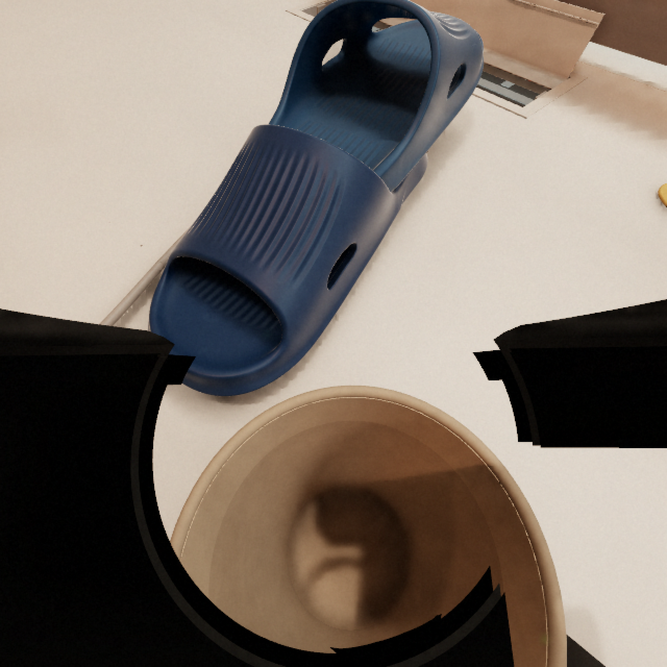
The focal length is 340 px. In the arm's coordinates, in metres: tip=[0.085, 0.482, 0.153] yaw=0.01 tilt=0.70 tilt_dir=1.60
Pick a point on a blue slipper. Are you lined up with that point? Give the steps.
Blue slipper: pixel (337, 207)
Spot straight below the gripper: (345, 574)
Offset right in the picture: about -0.001 m
Offset up in the picture: about 0.168 m
Picture right, in the arm's axes = (cos(yaw), sin(yaw)) = (cos(0.01), sin(0.01)) = (1.000, 0.010)
Picture up, in the arm's axes = (-sin(yaw), cos(yaw)) = (-0.010, 1.000)
Move = offset right * picture right + offset up * picture up = -0.001 * (1.000, 0.010) + 0.168 * (-0.010, 1.000) = (-0.003, 0.168) m
Target = tip + move = (0.085, 0.482) + (-0.003, 0.168) = (0.082, 0.650) m
Distance to move = sqrt((-0.003)^2 + 0.168^2) = 0.168 m
Lined up (within 0.02 m)? 0.168 >= 0.02, so no
